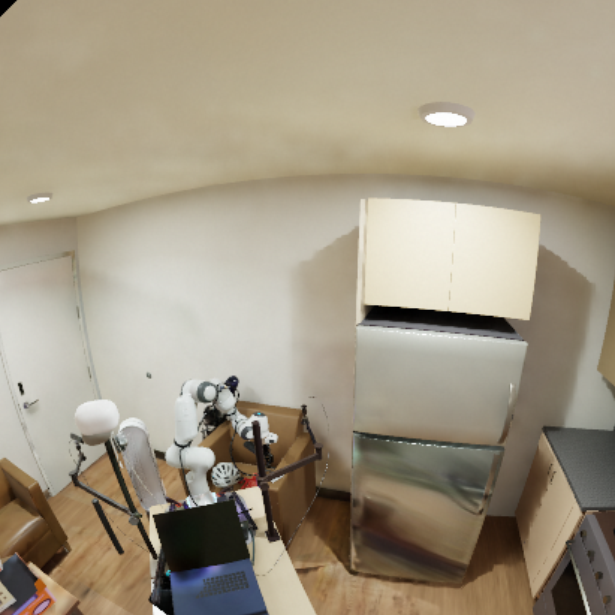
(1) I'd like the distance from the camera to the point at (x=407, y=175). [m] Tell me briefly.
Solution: Roughly 2.01 m.
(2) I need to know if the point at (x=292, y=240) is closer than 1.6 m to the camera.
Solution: No
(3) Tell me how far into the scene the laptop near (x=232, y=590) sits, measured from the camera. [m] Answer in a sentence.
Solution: The depth is 1.02 m.
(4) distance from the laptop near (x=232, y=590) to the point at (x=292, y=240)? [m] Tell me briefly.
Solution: ~2.00 m
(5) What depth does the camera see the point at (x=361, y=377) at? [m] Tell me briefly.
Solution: Estimated at 1.53 m.
